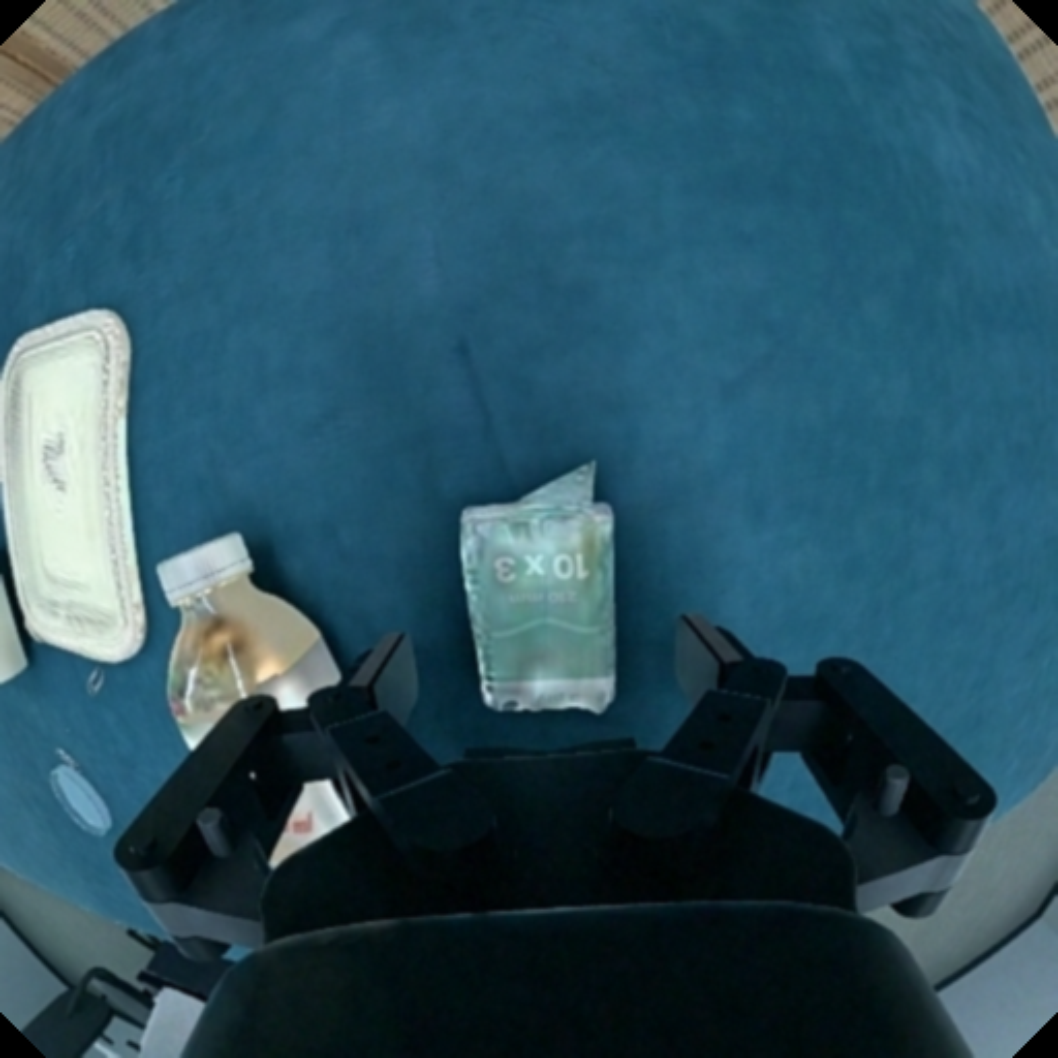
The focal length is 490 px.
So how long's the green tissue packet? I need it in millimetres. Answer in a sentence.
I'd guess 80 millimeters.
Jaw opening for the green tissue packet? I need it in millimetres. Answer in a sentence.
I'd say 49 millimeters.
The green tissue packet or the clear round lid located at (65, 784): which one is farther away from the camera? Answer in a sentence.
The clear round lid is more distant.
